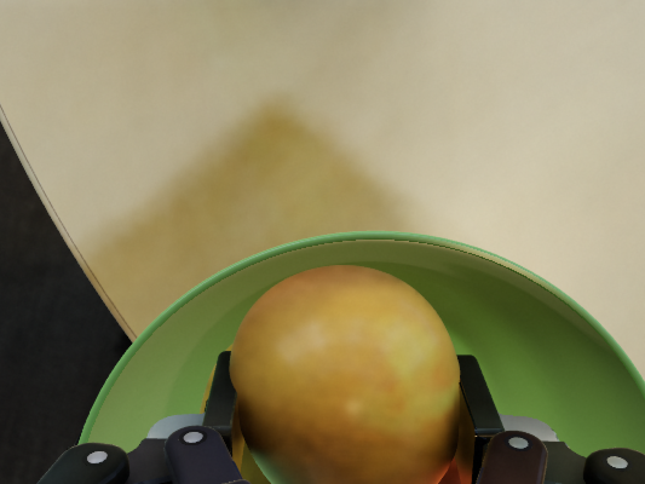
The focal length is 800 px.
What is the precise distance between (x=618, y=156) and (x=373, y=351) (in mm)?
143

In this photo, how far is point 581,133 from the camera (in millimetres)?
271

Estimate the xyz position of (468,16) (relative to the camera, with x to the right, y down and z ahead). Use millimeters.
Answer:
(49, -75, 267)

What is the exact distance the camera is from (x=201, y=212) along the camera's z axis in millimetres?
274

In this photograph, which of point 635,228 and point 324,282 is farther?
point 635,228

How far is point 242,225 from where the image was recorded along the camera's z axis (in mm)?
275

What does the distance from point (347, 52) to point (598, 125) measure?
3.46 inches

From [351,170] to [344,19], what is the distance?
0.050 metres

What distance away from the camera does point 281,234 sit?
27.5 cm

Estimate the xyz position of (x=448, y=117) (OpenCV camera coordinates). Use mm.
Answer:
(43, -42, 271)

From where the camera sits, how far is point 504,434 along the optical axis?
16.8 cm

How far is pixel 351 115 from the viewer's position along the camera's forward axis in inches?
10.66

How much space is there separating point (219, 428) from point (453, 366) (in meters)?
0.057

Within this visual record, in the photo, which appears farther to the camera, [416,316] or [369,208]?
[369,208]

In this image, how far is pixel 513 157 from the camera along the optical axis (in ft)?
0.892

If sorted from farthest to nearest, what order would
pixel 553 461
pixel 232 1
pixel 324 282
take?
pixel 232 1 > pixel 324 282 > pixel 553 461

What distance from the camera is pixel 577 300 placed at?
27.7 cm

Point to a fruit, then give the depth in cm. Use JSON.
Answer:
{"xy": [385, 413], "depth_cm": 17.2}
